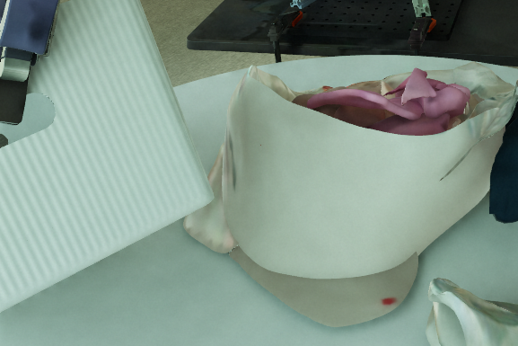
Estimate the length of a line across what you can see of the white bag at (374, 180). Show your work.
True size ≈ 26.6 cm
Endpoints: (226, 124), (463, 215)
Size in pixels = √((463 − 226)² + (215 − 124)²) = 254 px
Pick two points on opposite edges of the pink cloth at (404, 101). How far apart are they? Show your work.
True size ≈ 17.8 cm
Endpoints: (308, 101), (468, 101)
Size in pixels = 468 − 308 = 160 px
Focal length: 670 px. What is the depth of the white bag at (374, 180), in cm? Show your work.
Depth = focal length × true size / size in pixels = 670 × 26.6 / 254 = 70.2 cm
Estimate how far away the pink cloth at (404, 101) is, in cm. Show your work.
Depth = focal length × true size / size in pixels = 670 × 17.8 / 160 = 74.5 cm
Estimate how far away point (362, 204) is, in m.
0.639
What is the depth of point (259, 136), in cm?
65.5
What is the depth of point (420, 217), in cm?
65.8
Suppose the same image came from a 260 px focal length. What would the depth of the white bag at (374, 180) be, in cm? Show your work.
Depth = focal length × true size / size in pixels = 260 × 26.6 / 254 = 27.2 cm
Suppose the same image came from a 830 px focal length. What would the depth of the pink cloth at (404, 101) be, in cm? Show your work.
Depth = focal length × true size / size in pixels = 830 × 17.8 / 160 = 92.3 cm
